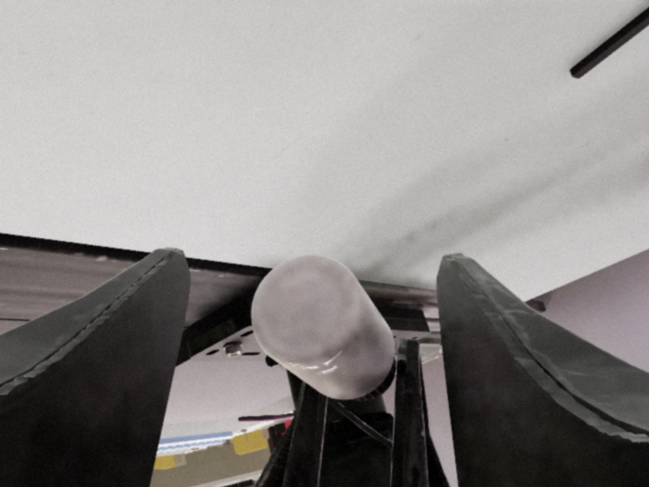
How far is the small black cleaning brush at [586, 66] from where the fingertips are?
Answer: ~7.3 in
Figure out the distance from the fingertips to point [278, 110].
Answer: ~4.9 in
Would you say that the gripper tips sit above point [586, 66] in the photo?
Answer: No
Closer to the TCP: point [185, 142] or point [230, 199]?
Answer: Point [185, 142]
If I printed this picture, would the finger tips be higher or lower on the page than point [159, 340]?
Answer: Higher
